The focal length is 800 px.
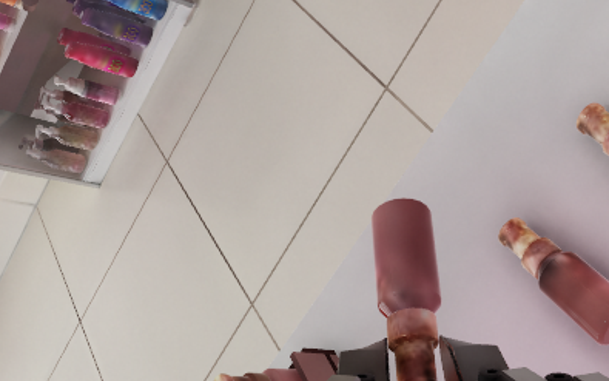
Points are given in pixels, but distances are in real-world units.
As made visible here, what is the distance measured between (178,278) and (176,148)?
333 millimetres

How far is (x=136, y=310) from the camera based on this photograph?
204.3cm

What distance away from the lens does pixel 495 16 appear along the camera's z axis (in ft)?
4.376

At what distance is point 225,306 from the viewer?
176.4 centimetres

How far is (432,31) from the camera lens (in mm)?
1439

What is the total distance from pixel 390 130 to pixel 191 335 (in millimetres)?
704

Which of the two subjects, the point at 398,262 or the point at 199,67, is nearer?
the point at 398,262

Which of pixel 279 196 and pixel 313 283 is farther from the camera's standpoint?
pixel 279 196

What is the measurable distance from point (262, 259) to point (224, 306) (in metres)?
0.155

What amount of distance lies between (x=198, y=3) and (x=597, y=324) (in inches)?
76.30

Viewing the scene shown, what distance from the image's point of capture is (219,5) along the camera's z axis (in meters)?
2.011

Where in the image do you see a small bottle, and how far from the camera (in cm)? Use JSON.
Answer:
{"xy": [397, 246], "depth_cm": 23.4}

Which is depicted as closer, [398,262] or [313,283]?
[398,262]

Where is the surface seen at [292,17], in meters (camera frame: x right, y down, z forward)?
(-0.027, -0.383, 1.771)

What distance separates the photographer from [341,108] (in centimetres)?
159.2

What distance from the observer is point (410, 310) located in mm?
225

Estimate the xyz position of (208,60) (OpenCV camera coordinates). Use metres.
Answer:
(-0.237, -0.322, 2.001)

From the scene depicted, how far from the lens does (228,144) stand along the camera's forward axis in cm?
186.8
